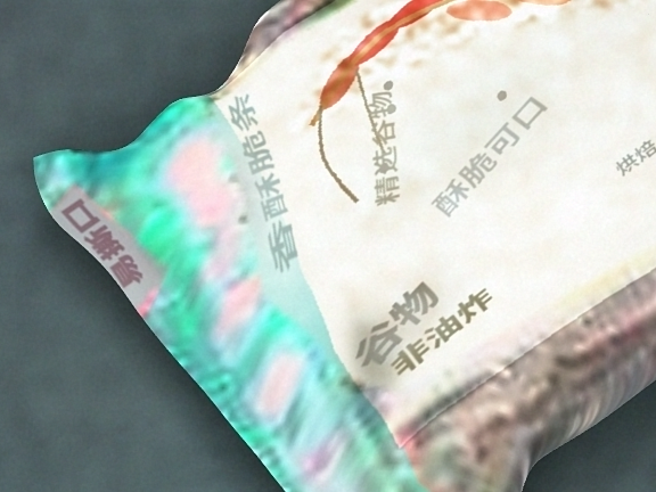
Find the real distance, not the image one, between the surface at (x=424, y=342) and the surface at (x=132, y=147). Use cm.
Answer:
10.2 centimetres
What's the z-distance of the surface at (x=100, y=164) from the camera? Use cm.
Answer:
89.1 centimetres
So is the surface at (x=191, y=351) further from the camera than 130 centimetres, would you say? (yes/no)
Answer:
no
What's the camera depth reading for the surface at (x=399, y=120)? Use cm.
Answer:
86.4 centimetres
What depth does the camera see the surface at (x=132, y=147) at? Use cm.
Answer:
88.7 centimetres
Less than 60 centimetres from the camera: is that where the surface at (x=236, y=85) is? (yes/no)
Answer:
no
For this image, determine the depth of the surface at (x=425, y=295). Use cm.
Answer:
85.1 centimetres
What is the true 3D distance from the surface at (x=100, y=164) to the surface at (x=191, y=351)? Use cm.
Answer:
5.8 centimetres
